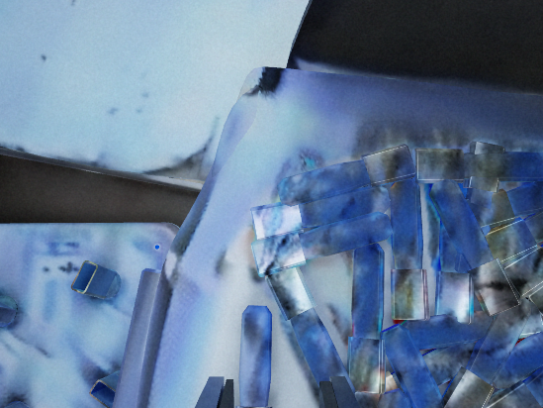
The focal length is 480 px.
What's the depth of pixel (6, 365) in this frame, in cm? The camera is 30.1 cm from pixel (6, 365).
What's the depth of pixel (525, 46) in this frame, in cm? The camera is 15.8 cm from pixel (525, 46).
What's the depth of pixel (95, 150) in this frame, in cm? The camera is 32.4 cm from pixel (95, 150).
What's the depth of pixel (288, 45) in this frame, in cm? The camera is 34.4 cm from pixel (288, 45).
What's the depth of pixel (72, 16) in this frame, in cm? The camera is 34.8 cm from pixel (72, 16).
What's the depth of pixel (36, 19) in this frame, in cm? The camera is 34.7 cm from pixel (36, 19).
